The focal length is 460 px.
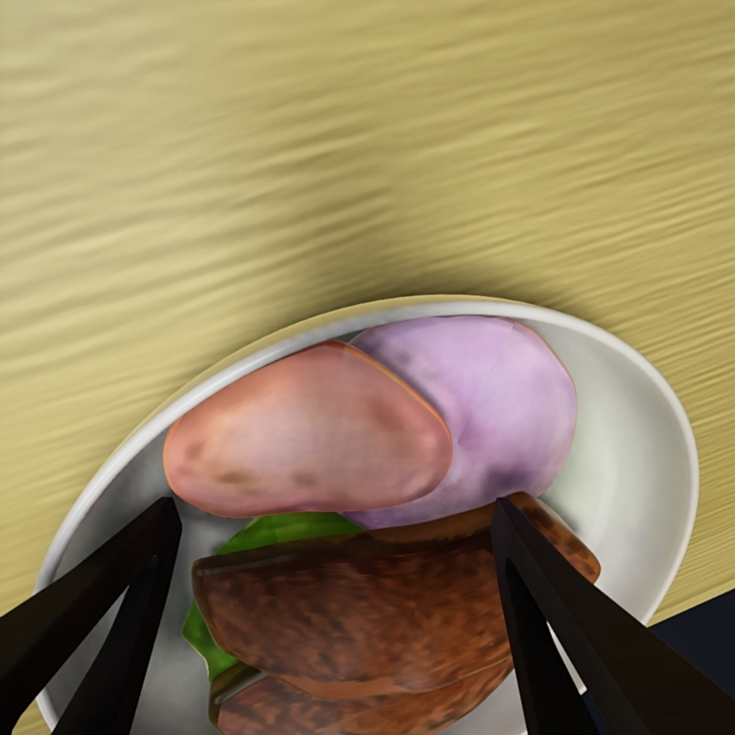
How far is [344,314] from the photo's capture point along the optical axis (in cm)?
9.8

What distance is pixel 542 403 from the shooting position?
13.7 cm

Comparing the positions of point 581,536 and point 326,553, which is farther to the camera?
point 581,536

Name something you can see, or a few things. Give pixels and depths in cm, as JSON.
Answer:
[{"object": "steak", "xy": [394, 585], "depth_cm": 15.2}]

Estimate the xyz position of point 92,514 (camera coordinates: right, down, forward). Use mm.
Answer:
(-67, 36, 112)

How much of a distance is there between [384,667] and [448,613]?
0.101ft

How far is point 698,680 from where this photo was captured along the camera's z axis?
0.070 m

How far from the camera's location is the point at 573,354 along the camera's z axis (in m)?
0.140

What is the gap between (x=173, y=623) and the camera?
153 millimetres

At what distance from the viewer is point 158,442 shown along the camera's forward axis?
118 millimetres

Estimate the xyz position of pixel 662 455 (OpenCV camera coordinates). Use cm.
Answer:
(9.9, 2.9, 15.5)

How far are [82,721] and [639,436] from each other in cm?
17.3

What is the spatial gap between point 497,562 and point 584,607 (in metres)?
0.043

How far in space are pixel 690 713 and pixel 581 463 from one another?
0.113 metres

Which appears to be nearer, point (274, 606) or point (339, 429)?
point (339, 429)

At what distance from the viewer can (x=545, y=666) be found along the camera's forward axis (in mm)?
107

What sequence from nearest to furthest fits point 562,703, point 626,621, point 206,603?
point 626,621
point 562,703
point 206,603

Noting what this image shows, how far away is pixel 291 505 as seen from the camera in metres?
0.131
